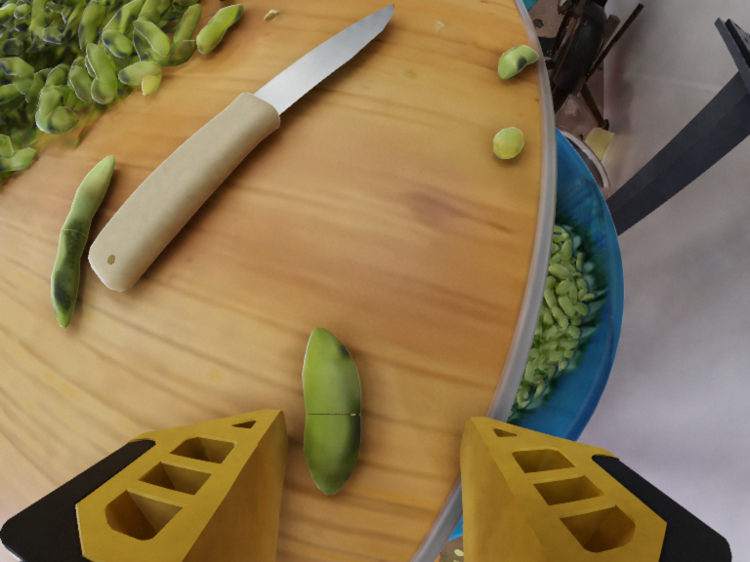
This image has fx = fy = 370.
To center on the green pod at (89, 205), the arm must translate left.
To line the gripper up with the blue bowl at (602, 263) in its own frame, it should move 182 mm right and 21 mm down.
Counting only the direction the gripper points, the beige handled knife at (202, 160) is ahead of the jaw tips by 41 mm.
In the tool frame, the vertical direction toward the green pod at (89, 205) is up.
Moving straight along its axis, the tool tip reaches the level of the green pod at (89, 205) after 36 mm.
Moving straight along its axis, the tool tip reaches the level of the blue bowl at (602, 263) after 184 mm.
